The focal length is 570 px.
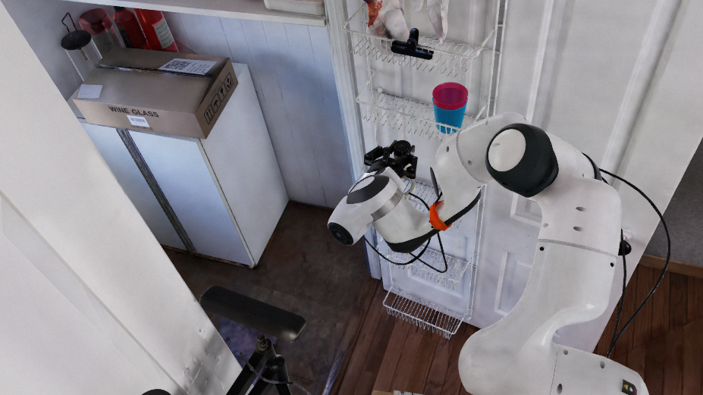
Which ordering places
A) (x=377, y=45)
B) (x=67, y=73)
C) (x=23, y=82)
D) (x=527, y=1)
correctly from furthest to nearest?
(x=67, y=73), (x=377, y=45), (x=527, y=1), (x=23, y=82)

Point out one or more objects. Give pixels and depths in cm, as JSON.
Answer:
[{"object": "brown cardboard box", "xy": [174, 83], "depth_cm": 181.2}, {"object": "black bag clip", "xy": [400, 49], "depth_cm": 112.0}, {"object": "red container", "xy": [127, 18], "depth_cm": 191.2}, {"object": "pink cup", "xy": [456, 98], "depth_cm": 129.5}, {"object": "clear cylindrical container", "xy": [84, 63], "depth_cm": 198.0}]

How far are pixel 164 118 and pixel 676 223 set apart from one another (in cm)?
202.7

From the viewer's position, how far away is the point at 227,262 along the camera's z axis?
2.449 metres

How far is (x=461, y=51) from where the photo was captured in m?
1.232

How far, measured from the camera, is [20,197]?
566 millimetres

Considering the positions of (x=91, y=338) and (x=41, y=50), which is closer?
(x=91, y=338)

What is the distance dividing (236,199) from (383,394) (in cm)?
113.5

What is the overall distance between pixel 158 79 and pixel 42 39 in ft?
1.489

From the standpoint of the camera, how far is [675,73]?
40.79 inches

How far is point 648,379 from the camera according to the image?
77.68 inches

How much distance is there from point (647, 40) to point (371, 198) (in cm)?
58.3

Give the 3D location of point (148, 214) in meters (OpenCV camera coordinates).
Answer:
(-0.834, 0.068, 2.331)

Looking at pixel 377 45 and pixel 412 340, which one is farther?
pixel 412 340

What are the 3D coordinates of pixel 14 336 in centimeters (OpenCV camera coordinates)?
(-36.1, 14.8, 60.6)

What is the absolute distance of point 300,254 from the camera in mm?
2443

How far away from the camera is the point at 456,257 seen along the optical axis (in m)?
1.851

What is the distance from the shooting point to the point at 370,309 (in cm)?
224.3
